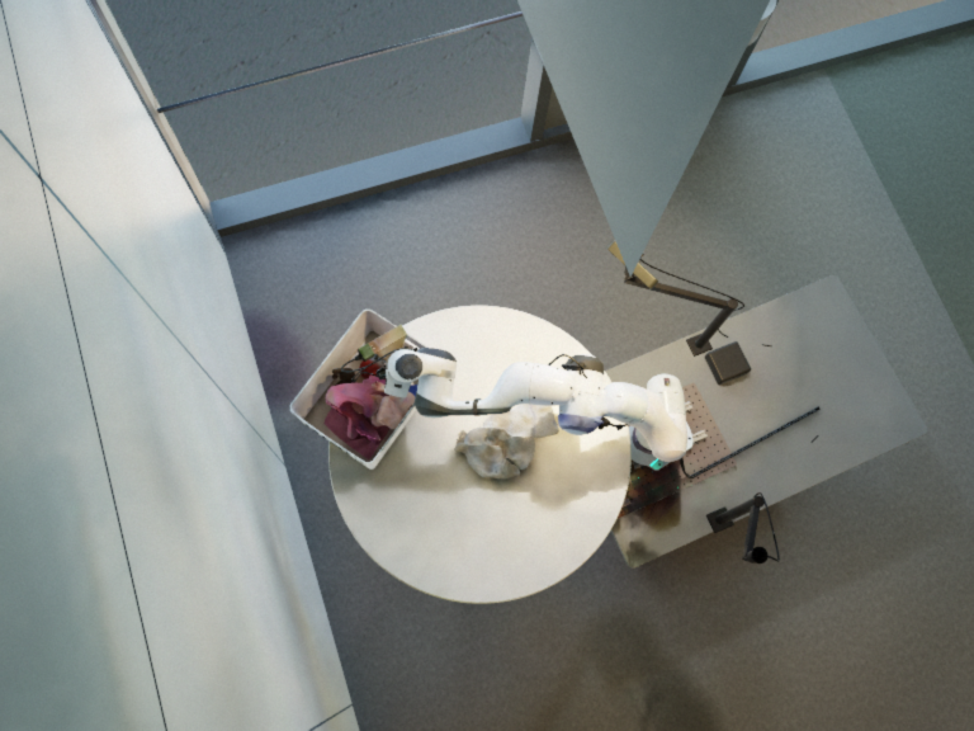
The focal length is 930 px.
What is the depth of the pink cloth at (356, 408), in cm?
281.8
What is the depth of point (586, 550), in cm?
274.2
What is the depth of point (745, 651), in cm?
373.6
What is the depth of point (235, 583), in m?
2.066
